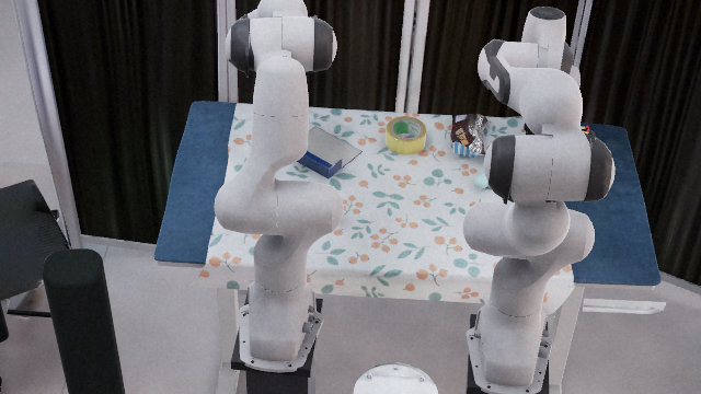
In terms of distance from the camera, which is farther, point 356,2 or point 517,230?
point 356,2

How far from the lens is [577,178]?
1.92 meters

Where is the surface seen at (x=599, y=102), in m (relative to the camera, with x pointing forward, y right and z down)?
(3.313, 0.716, -0.272)

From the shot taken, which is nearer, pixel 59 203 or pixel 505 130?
pixel 505 130

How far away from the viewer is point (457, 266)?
8.823 feet

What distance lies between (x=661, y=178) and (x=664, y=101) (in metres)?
0.28

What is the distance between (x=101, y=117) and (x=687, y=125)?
65.30 inches

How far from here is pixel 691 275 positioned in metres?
3.55

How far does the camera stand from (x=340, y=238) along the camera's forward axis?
274.8 cm

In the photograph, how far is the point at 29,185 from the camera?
327.8 cm

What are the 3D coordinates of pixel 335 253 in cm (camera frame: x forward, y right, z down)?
(270.9, -3.5, 13.3)

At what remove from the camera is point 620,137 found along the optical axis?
3.06 m

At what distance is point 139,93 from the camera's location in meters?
3.24

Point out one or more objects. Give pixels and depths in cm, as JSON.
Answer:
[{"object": "spectacle case", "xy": [325, 151], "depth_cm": 297.4}, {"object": "brown snack bag", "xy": [466, 132], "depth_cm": 297.8}, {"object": "yellow tape roll", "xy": [414, 148], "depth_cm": 296.5}, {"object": "tall black column", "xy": [93, 339], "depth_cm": 293.4}]

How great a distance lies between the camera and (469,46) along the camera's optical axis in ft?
10.62

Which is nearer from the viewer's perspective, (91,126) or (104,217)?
(91,126)

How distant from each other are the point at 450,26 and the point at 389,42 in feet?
0.59

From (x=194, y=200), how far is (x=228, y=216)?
583 millimetres
